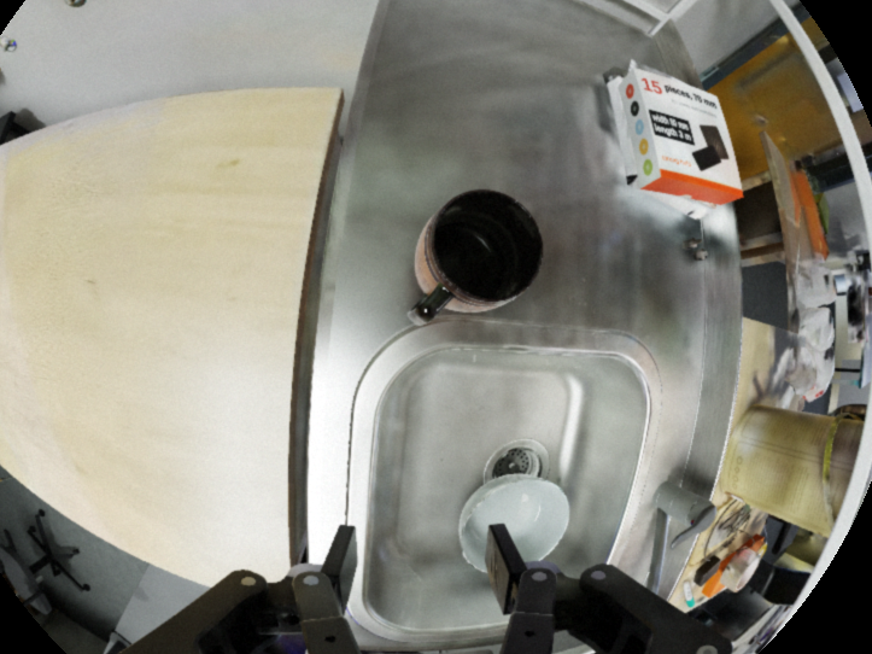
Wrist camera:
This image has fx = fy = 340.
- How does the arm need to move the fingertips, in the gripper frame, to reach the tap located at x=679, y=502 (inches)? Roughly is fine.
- It's 14 inches right, 5 inches down and 8 inches forward.
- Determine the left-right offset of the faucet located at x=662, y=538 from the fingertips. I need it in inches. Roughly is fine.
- Just about 13 inches right.
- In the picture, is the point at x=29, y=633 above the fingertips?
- No.
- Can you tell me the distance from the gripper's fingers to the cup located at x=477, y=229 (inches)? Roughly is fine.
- The gap is 11 inches.
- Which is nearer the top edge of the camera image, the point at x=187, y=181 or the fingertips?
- The point at x=187, y=181 is nearer the top of the camera image than the fingertips.
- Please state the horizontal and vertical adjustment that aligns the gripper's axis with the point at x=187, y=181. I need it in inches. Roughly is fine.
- Correction is 10 inches left and 10 inches up.
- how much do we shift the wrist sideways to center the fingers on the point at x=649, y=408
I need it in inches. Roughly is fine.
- For the point at x=649, y=408: 12 inches right.
